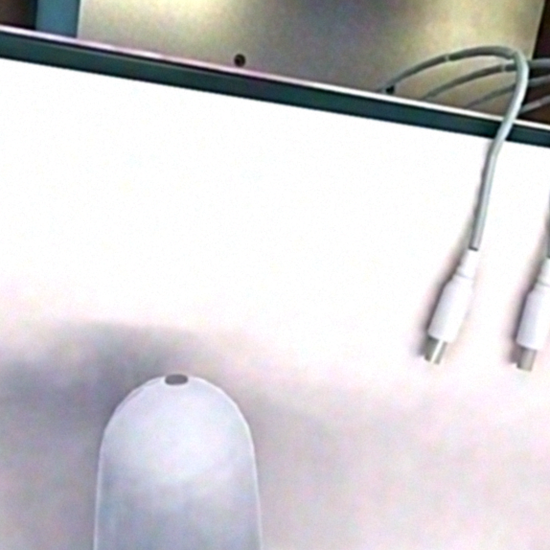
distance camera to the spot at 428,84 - 627 mm.
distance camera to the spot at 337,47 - 584 mm.
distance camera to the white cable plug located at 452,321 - 211 mm.
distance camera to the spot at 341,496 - 226 mm.
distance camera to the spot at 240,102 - 179 mm.
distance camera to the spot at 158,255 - 181 mm.
